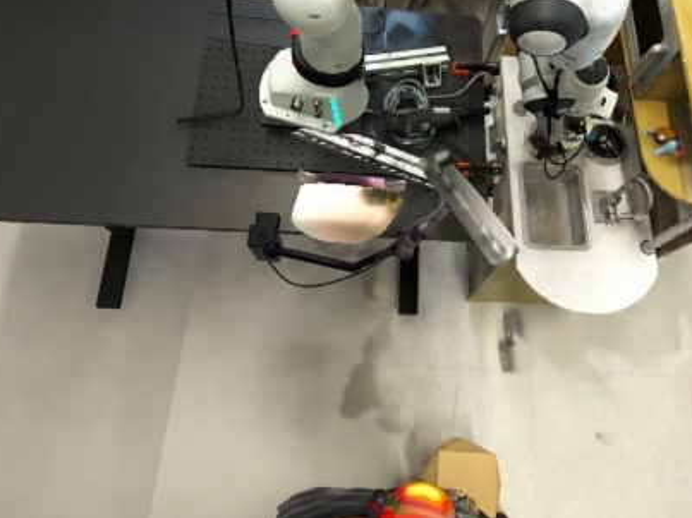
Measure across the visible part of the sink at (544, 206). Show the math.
Real span ≈ 18.8 cm
Edges: (520, 208), (587, 203)
Apparent span = √((587 - 520)² + (208 - 203)²) = 67 px
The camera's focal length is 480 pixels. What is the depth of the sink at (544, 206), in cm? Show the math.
Distance from the camera = focal length × real span / apparent span = 480 × 18.8 / 67 = 134.7 cm
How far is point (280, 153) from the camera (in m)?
1.018
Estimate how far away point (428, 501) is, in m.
0.939
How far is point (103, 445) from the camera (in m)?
1.503
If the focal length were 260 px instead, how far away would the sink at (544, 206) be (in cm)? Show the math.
Distance from the camera = focal length × real span / apparent span = 260 × 18.8 / 67 = 73.0 cm
